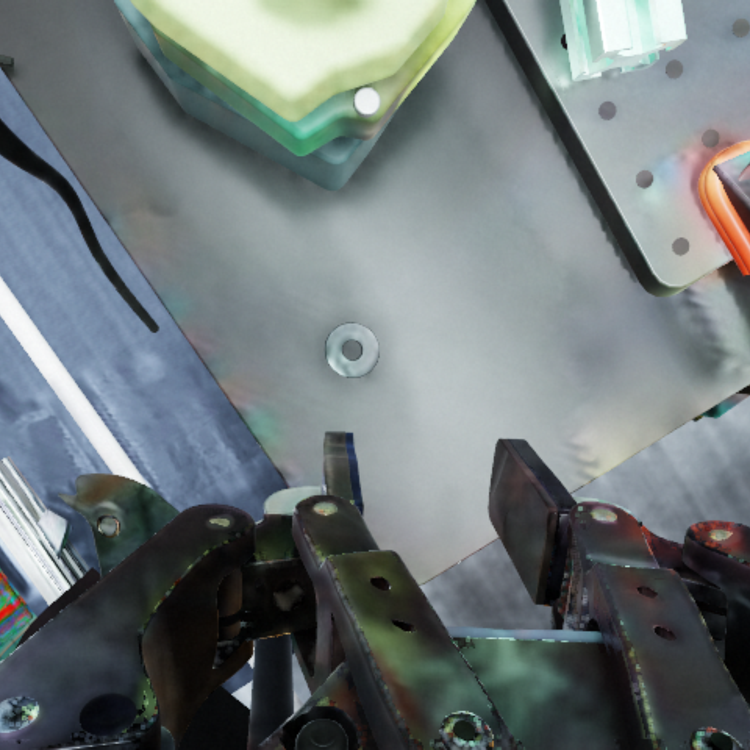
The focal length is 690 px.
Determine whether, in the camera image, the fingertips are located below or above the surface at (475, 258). Below
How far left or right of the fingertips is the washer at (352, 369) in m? 0.012 m to the left
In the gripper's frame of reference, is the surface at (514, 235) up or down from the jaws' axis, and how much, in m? 0.049 m up
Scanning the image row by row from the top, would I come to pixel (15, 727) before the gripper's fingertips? No
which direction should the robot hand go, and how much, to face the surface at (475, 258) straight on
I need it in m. 0.031 m to the right and 0.041 m up
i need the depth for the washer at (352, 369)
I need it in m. Approximately 0.237 m
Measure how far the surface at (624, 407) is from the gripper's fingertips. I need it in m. Approximately 0.114 m
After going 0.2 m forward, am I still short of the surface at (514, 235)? No
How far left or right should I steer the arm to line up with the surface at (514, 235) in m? 0.045 m to the right
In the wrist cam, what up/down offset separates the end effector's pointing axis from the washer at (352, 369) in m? 0.005 m up
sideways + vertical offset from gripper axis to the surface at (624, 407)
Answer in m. 0.086 m to the right and 0.010 m down
